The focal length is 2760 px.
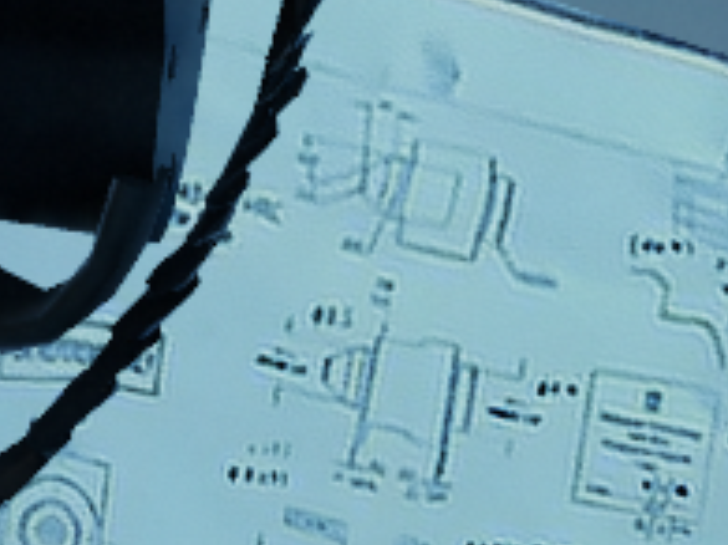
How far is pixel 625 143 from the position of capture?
61.5 cm

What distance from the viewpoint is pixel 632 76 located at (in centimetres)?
62.2

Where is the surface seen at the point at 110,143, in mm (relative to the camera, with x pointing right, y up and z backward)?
(-32, 16, -347)

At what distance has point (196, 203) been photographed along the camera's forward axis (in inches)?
22.48

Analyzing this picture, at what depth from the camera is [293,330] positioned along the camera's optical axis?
580mm

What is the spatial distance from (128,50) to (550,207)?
0.269m

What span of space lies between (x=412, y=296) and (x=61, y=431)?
0.241 metres

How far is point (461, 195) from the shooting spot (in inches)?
23.45

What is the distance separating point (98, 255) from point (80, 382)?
17 millimetres

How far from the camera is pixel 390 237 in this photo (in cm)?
59.0

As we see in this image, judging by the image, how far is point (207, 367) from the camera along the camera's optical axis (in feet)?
1.874

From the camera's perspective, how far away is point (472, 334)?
1.953ft

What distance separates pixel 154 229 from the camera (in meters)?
0.363

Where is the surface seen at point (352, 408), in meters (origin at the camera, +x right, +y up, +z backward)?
(-0.002, -0.029, -0.585)

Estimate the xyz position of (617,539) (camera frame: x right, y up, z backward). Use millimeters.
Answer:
(53, -56, -594)
